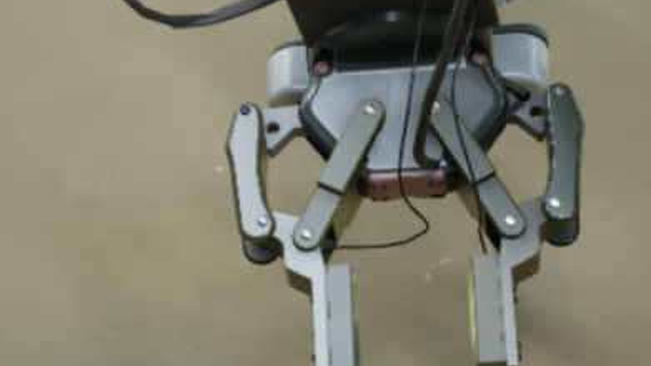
Looking at this photo, is pixel (392, 152) farther from the camera than pixel (57, 79)?
(a) No
(b) Yes
a

Give me the range from the camera to pixel (297, 32).
(a) 2.06 m
(b) 1.01 m
(c) 1.44 m
(d) 2.95 m
c

Which is farther out, pixel (525, 102) or pixel (149, 207)?
(a) pixel (149, 207)
(b) pixel (525, 102)
a

Would you say pixel (355, 143) is behind pixel (102, 215), depth-wise, from the camera's view?
(a) No
(b) Yes
a

